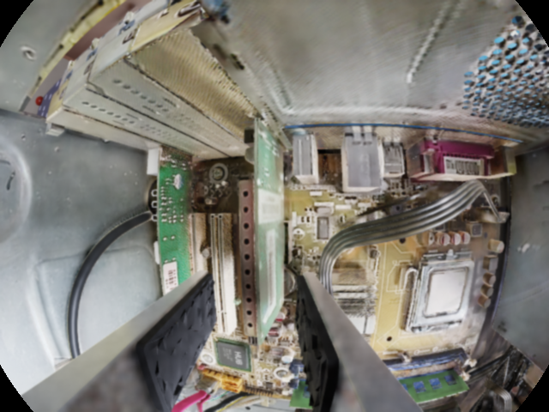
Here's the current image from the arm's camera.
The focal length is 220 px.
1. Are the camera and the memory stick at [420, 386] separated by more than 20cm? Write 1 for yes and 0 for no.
0
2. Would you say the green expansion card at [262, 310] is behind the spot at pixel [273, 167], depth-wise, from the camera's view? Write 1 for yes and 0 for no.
0
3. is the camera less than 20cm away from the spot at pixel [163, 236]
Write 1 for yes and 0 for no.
1
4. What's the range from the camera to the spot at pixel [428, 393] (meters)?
0.084
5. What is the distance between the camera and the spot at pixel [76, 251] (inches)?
2.8
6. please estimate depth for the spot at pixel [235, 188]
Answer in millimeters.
146
